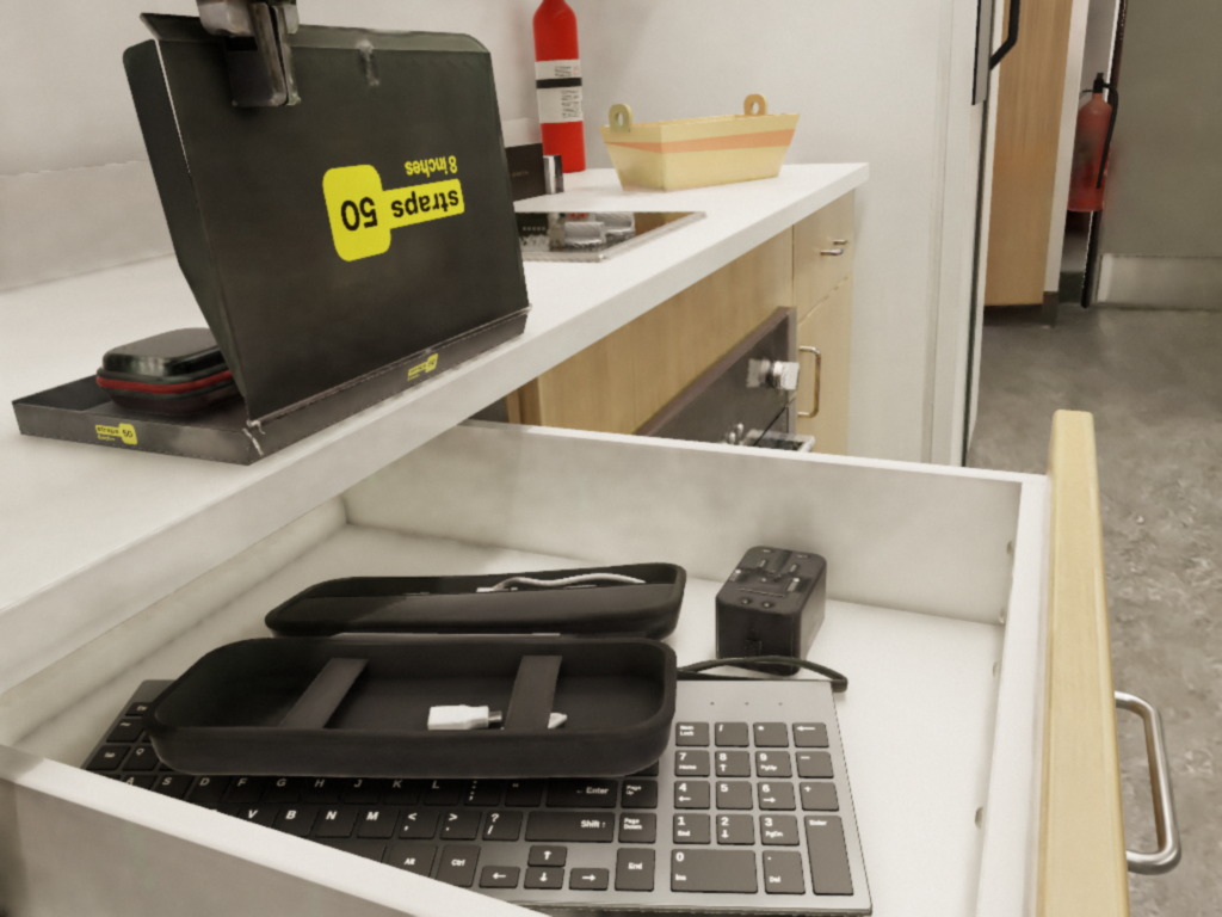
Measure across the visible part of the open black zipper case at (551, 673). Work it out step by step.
True size ≈ 32.3 cm
Edge pixels: (162, 692), (807, 661)
Size in pixels = √((807 - 162)² + (692 - 661)²) = 646 px
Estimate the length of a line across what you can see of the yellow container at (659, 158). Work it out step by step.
True size ≈ 29.5 cm
Edge pixels: (607, 151), (792, 138)
Size in pixels = √((792 - 607)² + (151 - 138)²) = 185 px
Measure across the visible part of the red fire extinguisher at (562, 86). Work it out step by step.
True size ≈ 8.5 cm
Edge pixels: (536, 88), (582, 85)
Size in pixels = √((582 - 536)² + (88 - 85)²) = 46 px
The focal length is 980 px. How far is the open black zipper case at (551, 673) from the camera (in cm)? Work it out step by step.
Distance from the camera = focal length × true size / size in pixels = 980 × 32.3 / 646 = 49.0 cm
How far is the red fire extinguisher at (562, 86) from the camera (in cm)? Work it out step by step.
Distance from the camera = focal length × true size / size in pixels = 980 × 8.5 / 46 = 181.1 cm
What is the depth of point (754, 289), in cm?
119.6
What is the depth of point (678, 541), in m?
0.645
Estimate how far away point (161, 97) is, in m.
0.389
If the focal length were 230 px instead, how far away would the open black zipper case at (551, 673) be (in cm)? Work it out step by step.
Distance from the camera = focal length × true size / size in pixels = 230 × 32.3 / 646 = 11.5 cm
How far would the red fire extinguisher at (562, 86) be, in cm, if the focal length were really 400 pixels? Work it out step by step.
Distance from the camera = focal length × true size / size in pixels = 400 × 8.5 / 46 = 73.9 cm
